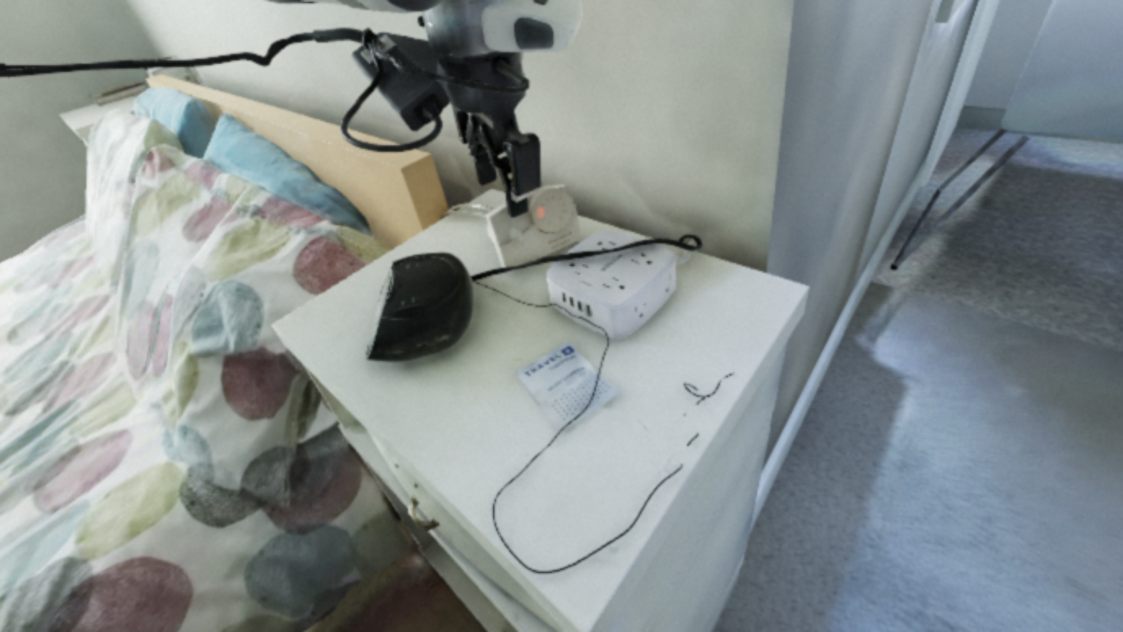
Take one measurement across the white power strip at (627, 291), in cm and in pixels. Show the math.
Real size ≈ 12.4 cm
Opposite edges: (553, 306), (675, 283)
Apparent size = sqrt((675 - 553)^2 + (306 - 283)^2) = 124 px
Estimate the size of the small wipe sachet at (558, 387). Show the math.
Real size ≈ 5.9 cm
Opposite edges: (537, 404), (590, 365)
Apparent size = sqrt((590 - 537)^2 + (404 - 365)^2) = 66 px
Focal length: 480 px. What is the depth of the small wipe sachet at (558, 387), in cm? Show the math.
Depth = focal length * real size / apparent size = 480 * 5.9 / 66 = 42.9 cm
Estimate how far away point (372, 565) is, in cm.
76.1
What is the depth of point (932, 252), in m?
1.43
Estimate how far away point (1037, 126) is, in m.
1.04
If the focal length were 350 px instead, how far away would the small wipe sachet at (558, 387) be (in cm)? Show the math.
Depth = focal length * real size / apparent size = 350 * 5.9 / 66 = 31.3 cm
